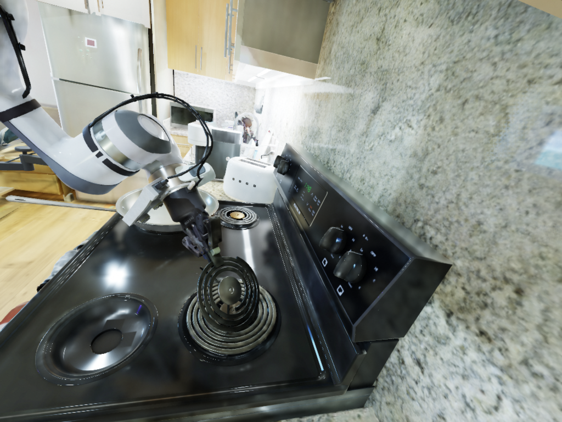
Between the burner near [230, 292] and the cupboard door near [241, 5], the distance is 85 cm.
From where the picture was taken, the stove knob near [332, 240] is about 42 cm away.
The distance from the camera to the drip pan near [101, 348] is 43 cm.
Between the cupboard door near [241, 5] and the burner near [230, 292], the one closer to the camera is the burner.
